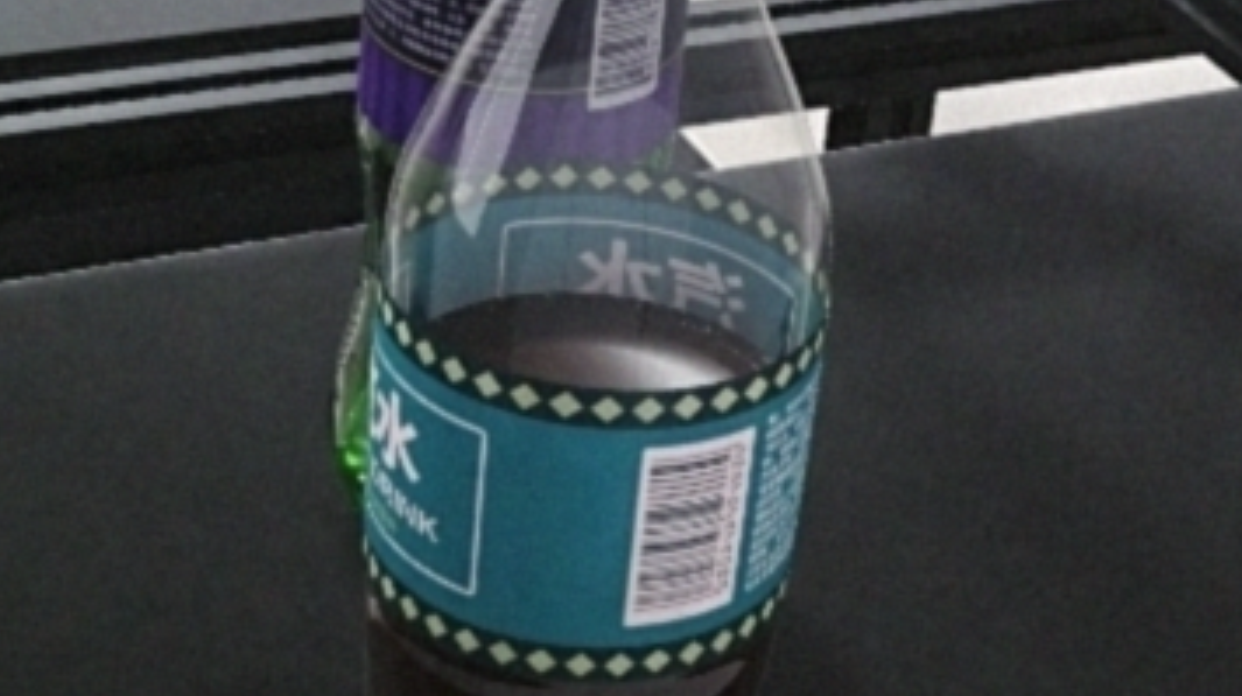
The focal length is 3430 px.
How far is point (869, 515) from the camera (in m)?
0.719
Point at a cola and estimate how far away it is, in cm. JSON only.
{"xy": [617, 498], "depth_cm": 45.5}
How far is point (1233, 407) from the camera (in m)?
0.775
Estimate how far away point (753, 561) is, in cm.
47.3
